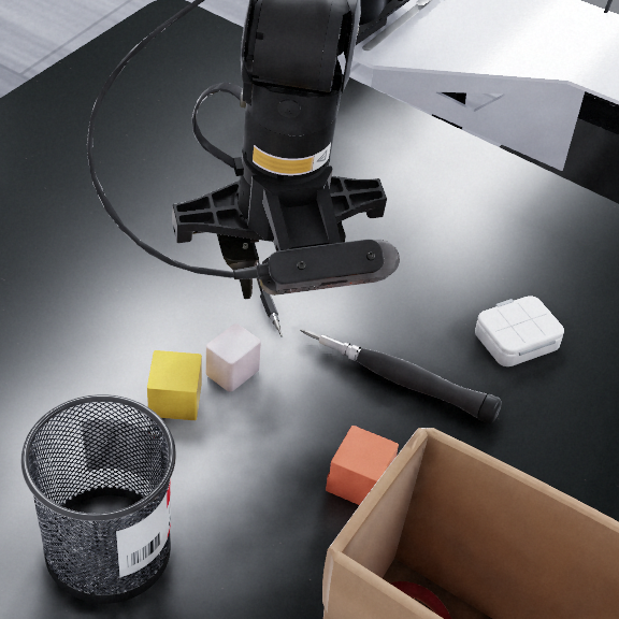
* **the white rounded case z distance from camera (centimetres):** 89.5
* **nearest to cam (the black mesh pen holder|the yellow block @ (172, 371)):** black mesh pen holder
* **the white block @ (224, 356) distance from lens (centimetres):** 85.8
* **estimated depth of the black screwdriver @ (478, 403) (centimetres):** 84.5
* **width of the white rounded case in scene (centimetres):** 5.5
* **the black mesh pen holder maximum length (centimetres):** 12.9
